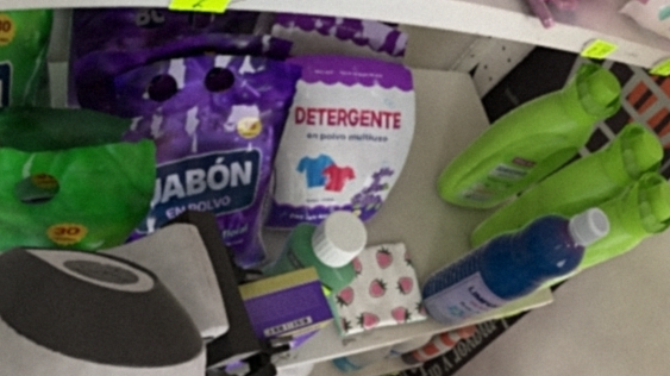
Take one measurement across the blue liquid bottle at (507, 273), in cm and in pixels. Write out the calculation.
Physical span ~ 7.3 cm
Edge pixels: (490, 239), (520, 299)
Apparent span = sqrt((520 - 490)**2 + (299 - 239)**2) = 67 px
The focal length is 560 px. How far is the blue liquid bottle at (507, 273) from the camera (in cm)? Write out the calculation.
Distance from the camera = focal length * physical span / apparent span = 560 * 7.3 / 67 = 61.0 cm
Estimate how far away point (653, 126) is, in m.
0.709
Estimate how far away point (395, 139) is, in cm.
64.1
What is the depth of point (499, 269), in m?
0.586
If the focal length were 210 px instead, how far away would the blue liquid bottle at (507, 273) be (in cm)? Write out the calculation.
Distance from the camera = focal length * physical span / apparent span = 210 * 7.3 / 67 = 22.9 cm
